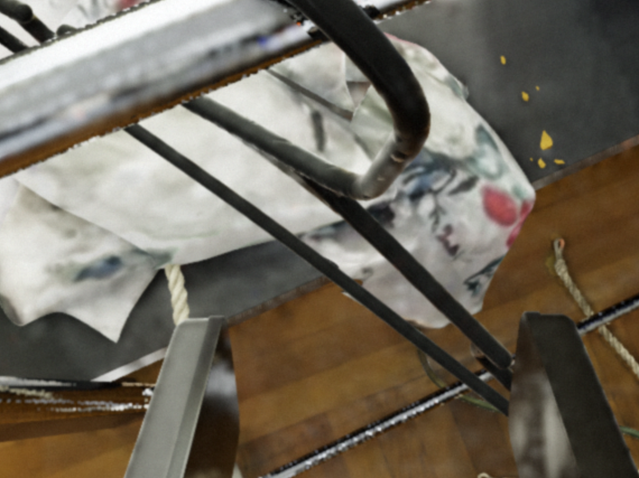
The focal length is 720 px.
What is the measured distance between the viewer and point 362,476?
36.96 inches

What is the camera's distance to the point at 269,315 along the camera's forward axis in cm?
98.6

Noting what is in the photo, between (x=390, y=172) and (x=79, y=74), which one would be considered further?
(x=390, y=172)

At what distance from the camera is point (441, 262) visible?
21.20 inches

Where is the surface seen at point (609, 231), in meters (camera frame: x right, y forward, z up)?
(0.404, 0.989, 0.011)

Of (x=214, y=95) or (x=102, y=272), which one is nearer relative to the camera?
(x=214, y=95)

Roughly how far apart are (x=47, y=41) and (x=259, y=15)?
3.5 centimetres

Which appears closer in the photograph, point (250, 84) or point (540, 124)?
point (250, 84)

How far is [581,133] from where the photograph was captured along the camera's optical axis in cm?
54.9

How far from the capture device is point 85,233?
1.678ft

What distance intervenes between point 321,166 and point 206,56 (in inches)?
3.33

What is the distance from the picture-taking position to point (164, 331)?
53.3 cm

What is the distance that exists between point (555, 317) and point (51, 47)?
3.47 inches

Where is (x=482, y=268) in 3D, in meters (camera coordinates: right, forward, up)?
(0.128, 0.561, -0.023)

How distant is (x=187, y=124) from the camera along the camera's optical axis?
0.481 m

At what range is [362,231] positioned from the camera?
0.221 metres
